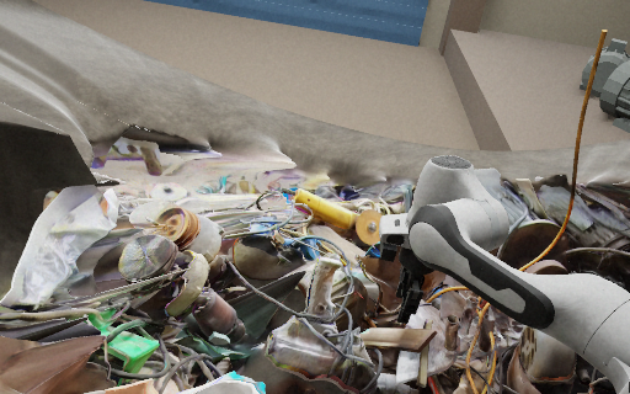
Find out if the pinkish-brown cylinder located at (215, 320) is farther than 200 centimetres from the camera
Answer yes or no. no
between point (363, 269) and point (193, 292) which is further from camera point (363, 269)
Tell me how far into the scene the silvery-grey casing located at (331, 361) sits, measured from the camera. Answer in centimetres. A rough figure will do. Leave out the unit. 115
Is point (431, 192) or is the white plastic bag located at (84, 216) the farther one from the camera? white plastic bag located at (84, 216)
